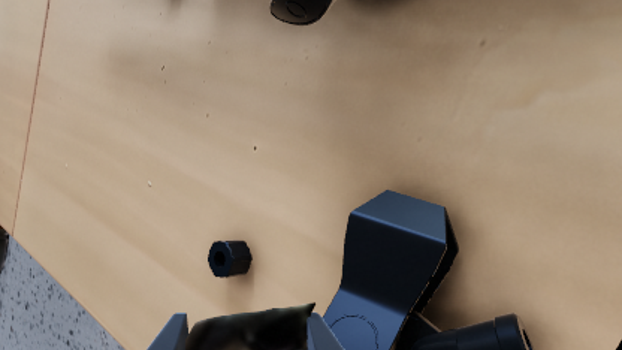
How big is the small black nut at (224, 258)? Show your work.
Real size ≈ 2.5 cm
Endpoints: (208, 260), (252, 257)
Apparent size = sqrt((252 - 208)^2 + (260 - 257)^2) = 44 px
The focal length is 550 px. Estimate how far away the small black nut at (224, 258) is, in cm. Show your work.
Distance = focal length * real size / apparent size = 550 * 2.5 / 44 = 31.2 cm
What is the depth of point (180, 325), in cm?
12.4
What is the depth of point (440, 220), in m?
0.212
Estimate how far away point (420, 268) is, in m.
0.207
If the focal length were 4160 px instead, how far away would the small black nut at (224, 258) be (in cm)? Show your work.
Distance = focal length * real size / apparent size = 4160 * 2.5 / 44 = 236.4 cm
